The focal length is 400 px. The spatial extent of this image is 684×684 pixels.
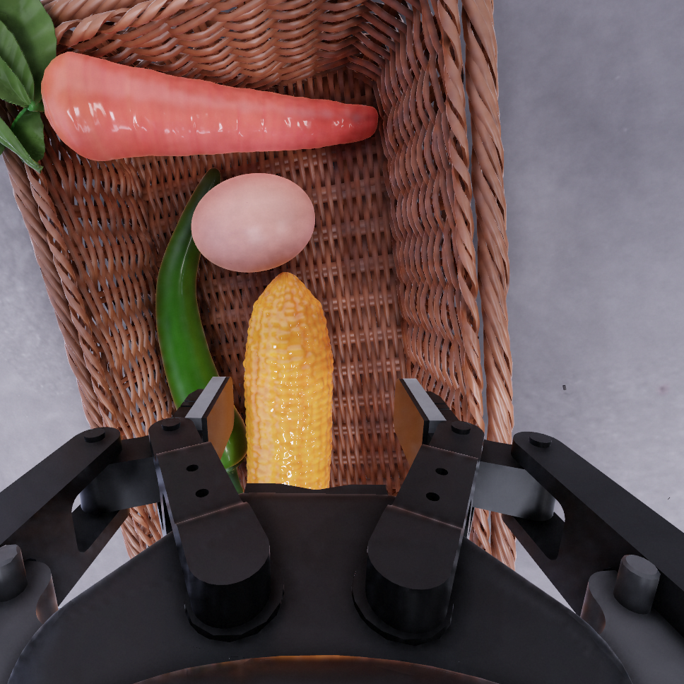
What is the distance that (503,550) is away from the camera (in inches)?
6.94

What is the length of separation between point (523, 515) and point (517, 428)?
13.1 centimetres

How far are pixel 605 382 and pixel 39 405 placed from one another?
1.167ft

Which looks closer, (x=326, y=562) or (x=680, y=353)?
(x=326, y=562)

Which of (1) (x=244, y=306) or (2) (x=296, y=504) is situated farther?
(1) (x=244, y=306)

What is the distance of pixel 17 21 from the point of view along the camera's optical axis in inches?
5.20

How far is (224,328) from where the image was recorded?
0.718 feet

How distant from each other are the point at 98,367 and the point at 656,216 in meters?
0.268

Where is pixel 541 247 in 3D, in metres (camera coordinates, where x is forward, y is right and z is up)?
(0.204, 0.096, 0.047)

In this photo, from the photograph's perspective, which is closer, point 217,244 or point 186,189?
point 217,244

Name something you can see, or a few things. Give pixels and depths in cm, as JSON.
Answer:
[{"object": "pinkish brown egg", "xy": [241, 205], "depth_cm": 15.8}, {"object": "orange red carrot", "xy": [117, 110], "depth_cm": 14.3}]

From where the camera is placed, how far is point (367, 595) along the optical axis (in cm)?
6.0

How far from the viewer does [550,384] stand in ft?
0.728

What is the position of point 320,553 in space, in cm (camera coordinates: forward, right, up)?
(6.9, -0.4, -3.6)

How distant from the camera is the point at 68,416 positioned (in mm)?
266

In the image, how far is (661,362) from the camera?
213 millimetres

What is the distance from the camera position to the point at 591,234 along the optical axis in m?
0.200

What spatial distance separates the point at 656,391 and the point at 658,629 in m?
0.183
